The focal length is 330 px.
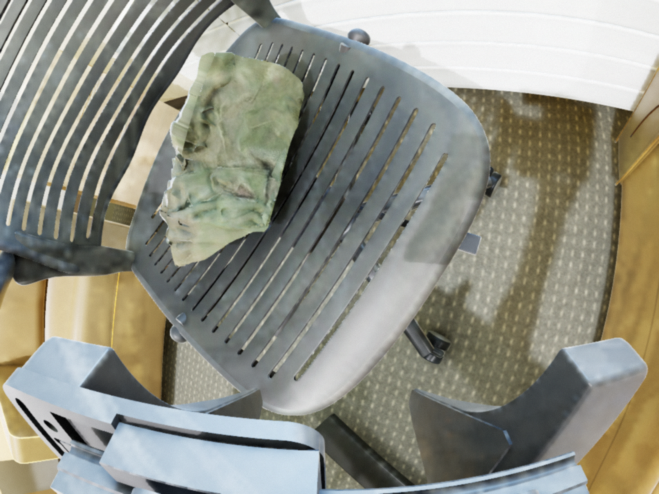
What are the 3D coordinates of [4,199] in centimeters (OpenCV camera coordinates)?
(-44.3, -6.4, 29.0)

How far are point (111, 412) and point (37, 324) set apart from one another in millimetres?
1536

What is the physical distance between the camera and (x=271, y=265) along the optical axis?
0.379 m

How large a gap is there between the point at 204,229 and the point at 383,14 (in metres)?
0.439

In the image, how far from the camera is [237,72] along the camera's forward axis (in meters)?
0.321

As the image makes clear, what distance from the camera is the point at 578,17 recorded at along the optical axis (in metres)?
0.292

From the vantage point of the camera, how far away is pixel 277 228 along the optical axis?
390 mm

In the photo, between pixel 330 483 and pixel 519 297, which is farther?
pixel 330 483

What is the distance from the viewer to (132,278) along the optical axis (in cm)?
90.5

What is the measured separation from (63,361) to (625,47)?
0.647m

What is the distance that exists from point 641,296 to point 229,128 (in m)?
0.608

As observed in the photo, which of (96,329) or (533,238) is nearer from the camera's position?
(533,238)

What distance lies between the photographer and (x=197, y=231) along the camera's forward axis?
355 millimetres

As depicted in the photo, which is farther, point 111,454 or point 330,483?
point 330,483

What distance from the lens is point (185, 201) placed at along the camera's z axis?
346 mm

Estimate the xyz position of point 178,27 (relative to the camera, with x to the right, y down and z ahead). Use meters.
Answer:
(-0.223, -0.324, 0.376)

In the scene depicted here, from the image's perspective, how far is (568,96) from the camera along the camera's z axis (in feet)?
1.558
